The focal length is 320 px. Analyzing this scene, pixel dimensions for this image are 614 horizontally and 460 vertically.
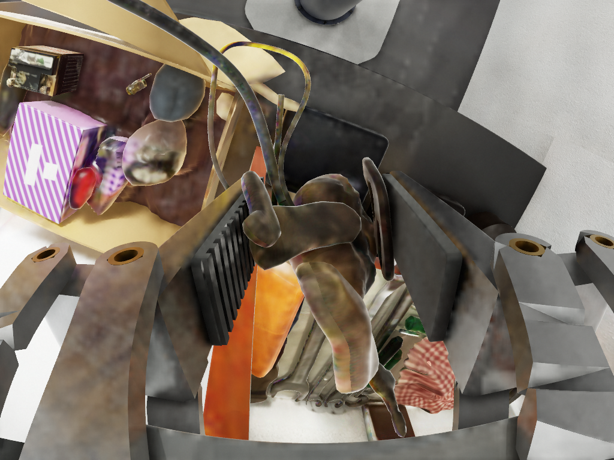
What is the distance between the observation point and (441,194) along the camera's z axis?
651 mm

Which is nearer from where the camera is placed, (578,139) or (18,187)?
(18,187)

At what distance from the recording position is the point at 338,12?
0.761 meters

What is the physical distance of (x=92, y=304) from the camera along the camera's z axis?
0.101 feet

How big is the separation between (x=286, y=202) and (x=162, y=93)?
34.6 cm

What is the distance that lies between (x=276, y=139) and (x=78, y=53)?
561 millimetres

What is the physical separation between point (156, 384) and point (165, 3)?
0.376 metres

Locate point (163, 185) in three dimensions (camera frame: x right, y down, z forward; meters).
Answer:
(-0.269, -0.084, 0.554)

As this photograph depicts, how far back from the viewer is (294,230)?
8.5 centimetres

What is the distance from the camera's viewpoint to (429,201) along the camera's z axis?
7.5cm

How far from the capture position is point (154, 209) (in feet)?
1.888

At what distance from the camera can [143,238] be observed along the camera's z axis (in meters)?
0.509

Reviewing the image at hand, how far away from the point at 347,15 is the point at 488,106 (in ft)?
1.914

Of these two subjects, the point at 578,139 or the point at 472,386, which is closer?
the point at 472,386

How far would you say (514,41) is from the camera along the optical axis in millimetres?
822

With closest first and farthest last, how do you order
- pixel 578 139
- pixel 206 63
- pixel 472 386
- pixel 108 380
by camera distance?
pixel 108 380 → pixel 472 386 → pixel 206 63 → pixel 578 139

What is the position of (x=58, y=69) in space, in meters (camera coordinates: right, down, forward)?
(-0.397, -0.256, 0.354)
